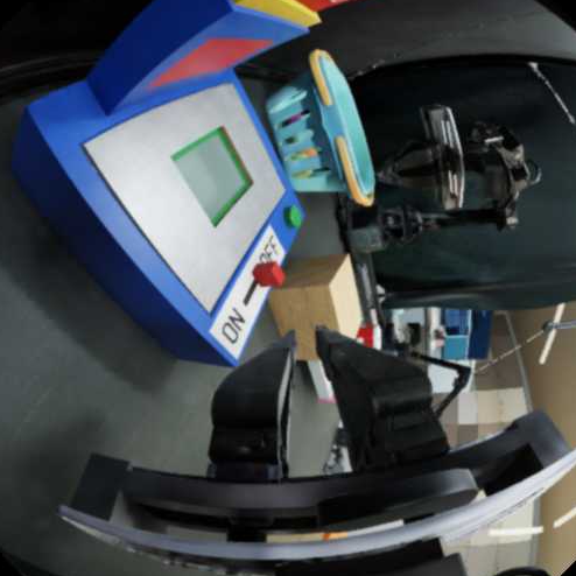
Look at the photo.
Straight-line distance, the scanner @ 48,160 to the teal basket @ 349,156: 35.0 cm.
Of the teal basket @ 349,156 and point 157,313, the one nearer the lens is point 157,313.
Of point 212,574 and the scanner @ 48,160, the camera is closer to the scanner @ 48,160.
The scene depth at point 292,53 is 33.1 cm.
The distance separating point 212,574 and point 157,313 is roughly 34.5 cm.
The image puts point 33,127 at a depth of 7.1 cm.
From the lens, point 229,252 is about 19.6 cm away.
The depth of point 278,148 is 41.3 cm.
